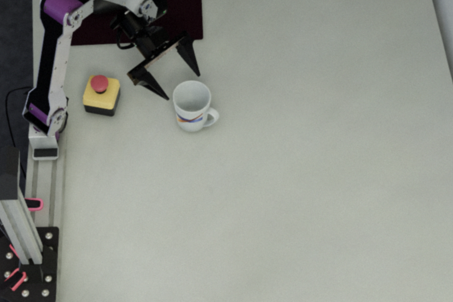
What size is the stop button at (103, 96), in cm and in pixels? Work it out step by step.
Real span ≈ 8.4 cm
Opposite edges: (84, 91), (118, 100)
Span in the image = sqrt((118 - 84)^2 + (100 - 91)^2) = 35 px
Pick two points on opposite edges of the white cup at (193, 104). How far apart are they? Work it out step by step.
Real span ≈ 8.4 cm
Opposite edges: (175, 111), (211, 98)
Span in the image = sqrt((211 - 175)^2 + (111 - 98)^2) = 38 px
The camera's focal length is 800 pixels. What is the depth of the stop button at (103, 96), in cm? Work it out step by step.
Distance = focal length * real span / span in the image = 800 * 8.4 / 35 = 192.0 cm
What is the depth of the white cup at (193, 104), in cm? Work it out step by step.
Distance = focal length * real span / span in the image = 800 * 8.4 / 38 = 176.8 cm
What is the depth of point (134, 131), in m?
1.807
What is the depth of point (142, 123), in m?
1.817
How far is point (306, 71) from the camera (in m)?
1.853
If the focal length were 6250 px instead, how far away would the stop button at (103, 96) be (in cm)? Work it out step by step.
Distance = focal length * real span / span in the image = 6250 * 8.4 / 35 = 1500.0 cm
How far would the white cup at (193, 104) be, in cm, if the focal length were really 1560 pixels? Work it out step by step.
Distance = focal length * real span / span in the image = 1560 * 8.4 / 38 = 344.8 cm
